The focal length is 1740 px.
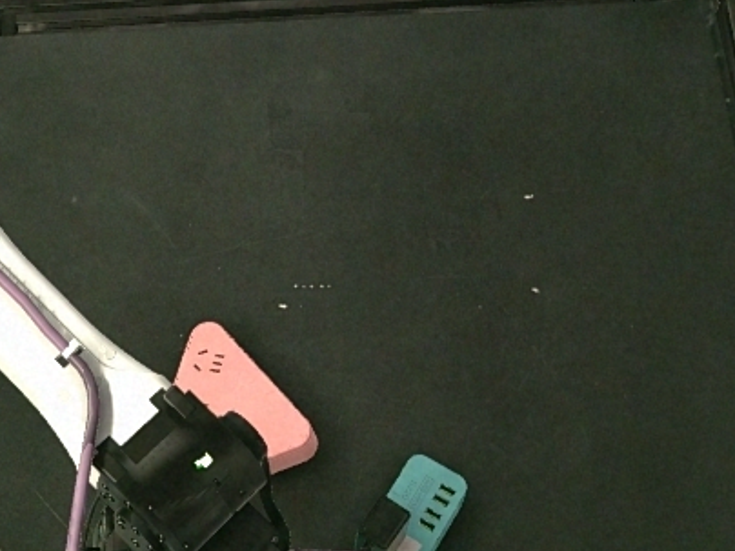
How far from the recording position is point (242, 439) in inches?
37.19

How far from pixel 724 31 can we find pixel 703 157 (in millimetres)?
148

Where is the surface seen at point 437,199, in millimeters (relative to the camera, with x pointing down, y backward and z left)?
(-64, -1453, -58)

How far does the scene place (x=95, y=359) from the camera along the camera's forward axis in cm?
93.4

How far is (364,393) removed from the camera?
1374 mm

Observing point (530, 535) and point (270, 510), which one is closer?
point (270, 510)

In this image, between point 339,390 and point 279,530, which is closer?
point 279,530

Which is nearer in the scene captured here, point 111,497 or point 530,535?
point 111,497

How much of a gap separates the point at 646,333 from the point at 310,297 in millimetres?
272

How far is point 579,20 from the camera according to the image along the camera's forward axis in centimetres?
153.8

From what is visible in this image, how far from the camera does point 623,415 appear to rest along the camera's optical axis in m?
1.38

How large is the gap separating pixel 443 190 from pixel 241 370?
0.25 meters

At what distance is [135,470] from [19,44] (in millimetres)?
680

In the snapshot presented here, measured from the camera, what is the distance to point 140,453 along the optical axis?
0.92 metres

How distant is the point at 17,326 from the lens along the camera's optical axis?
36.72 inches

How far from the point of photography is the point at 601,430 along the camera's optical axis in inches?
53.98

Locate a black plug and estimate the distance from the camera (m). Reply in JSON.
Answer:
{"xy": [386, 528], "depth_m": 1.243}

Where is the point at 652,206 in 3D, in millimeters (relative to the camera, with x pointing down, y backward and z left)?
(-58, -1461, -237)
